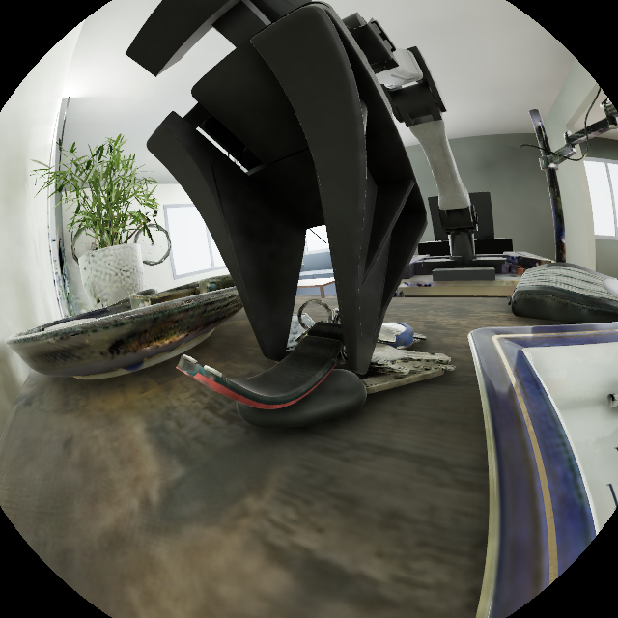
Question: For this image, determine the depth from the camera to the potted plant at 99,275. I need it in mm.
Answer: 409

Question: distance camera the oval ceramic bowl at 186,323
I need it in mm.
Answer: 146

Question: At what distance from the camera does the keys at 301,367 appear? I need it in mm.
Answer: 98

